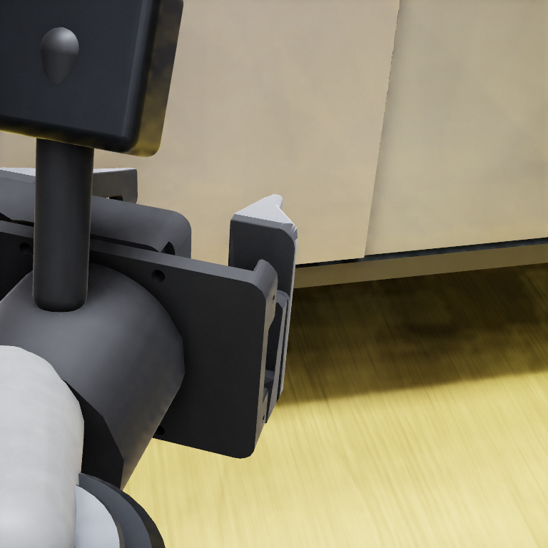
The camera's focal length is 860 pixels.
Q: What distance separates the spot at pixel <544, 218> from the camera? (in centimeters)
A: Its depth is about 49.0cm.
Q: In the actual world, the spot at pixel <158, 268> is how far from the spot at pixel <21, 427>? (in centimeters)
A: My estimate is 7.5cm.
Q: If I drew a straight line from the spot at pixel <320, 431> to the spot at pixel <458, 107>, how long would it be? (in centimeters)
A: Best guess: 22.9cm.
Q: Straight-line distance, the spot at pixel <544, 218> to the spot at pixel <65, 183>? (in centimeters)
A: Roughly 35.0cm.
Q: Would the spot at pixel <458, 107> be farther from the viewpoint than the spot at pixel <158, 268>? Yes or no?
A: Yes.
